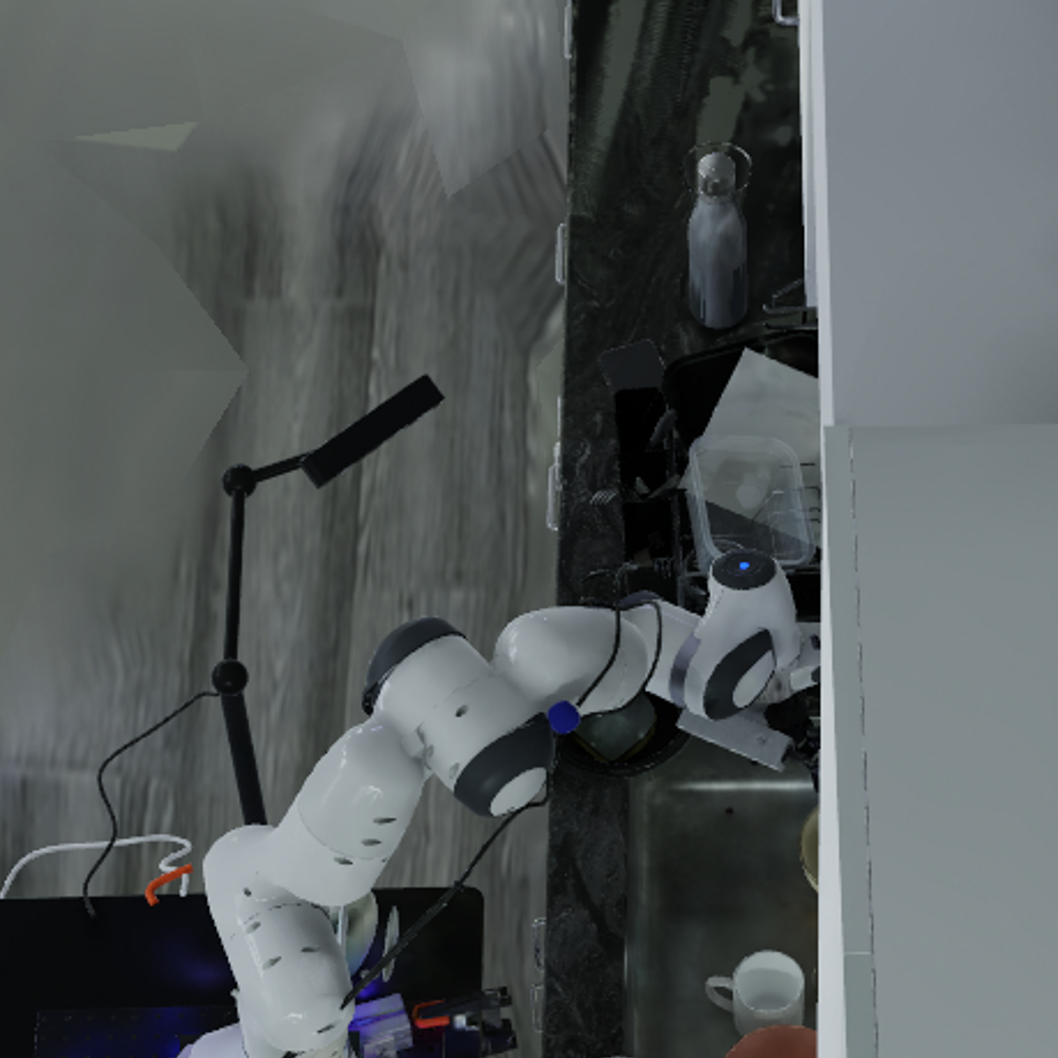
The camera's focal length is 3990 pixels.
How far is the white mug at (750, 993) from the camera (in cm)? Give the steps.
Physical size ≈ 10.6 cm
Edges: (712, 1002), (804, 983)
Apparent size = √((804 − 712)² + (1002 − 983)²) = 94 px
Depth = focal length × physical size ÷ apparent size = 3990 × 10.6 ÷ 94 = 449.9 cm
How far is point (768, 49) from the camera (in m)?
5.197
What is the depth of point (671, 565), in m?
4.481
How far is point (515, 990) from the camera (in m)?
5.313
